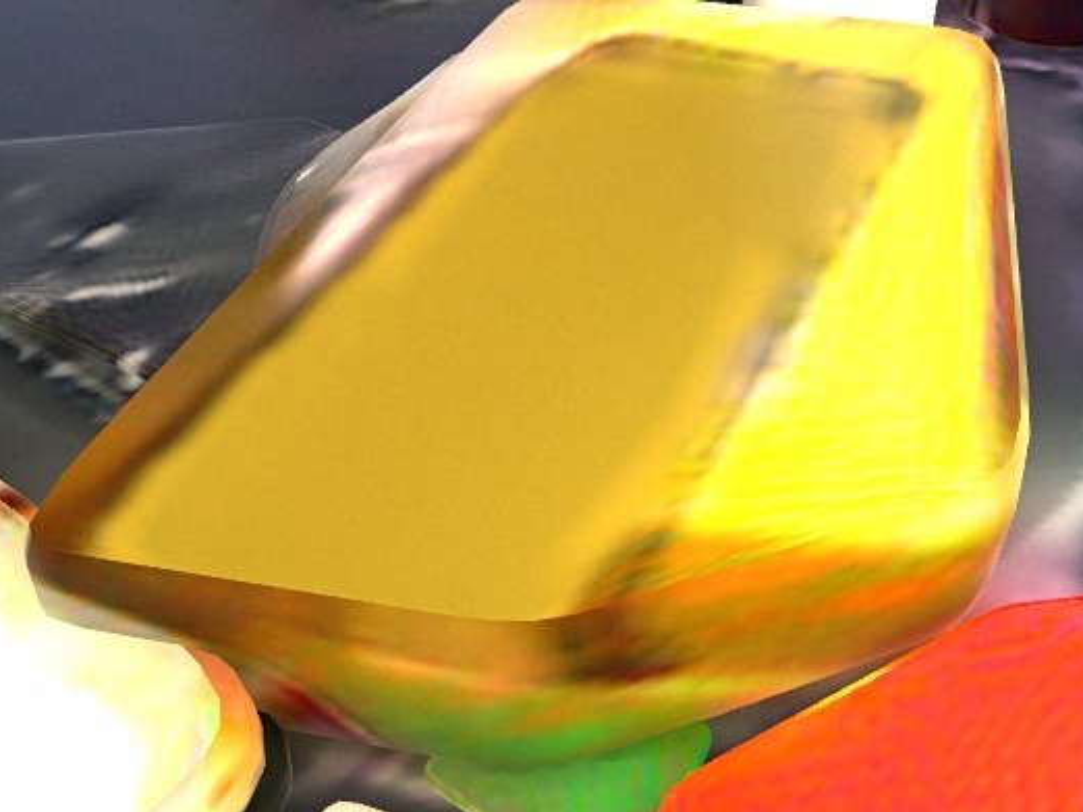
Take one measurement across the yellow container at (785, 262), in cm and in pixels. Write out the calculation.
Actual size ≈ 14.3 cm
Edges: (145, 383), (1026, 383)
Size in pixels = 1026 - 145 = 881 px
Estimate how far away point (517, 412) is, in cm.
18.7
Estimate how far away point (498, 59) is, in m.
0.27
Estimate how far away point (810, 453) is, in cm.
17.9
